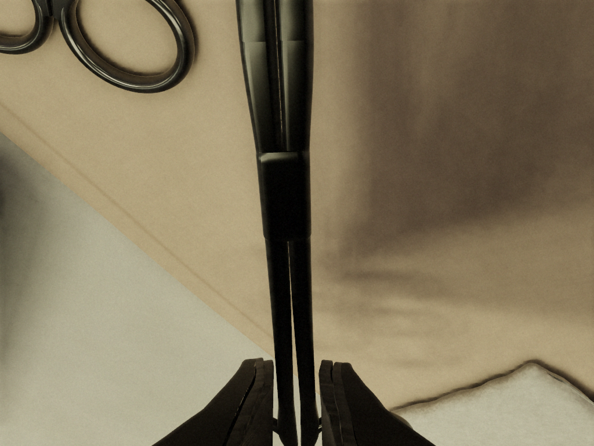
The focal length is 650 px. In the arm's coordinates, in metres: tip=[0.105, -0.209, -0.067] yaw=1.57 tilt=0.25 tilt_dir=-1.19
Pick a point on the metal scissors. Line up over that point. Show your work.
Metal scissors: pixel (166, 10)
Going straight down, the gripper lands at: (326, 242)
Offset right in the image ≈ -0.030 m
Offset up in the image ≈ 0.062 m
Image right, in the arm's axes = (cos(yaw), sin(yaw)) = (cos(1.57), sin(1.57)) = (0.001, 1.000)
Image up, in the arm's axes = (-sin(yaw), cos(yaw)) = (-1.000, 0.001)
Move = offset right × image right + offset up × image up = -0.030 × (0.001, 1.000) + 0.062 × (-1.000, 0.001) = (-0.062, -0.030) m
Goal = tip + move = (0.105, -0.209) + (-0.062, -0.030) = (0.043, -0.239) m
Length of the move = √((-0.062)² + (-0.030)²) = 0.069 m
Lined up before the move (within 0.02 m)? 0.069 ≥ 0.02, so no
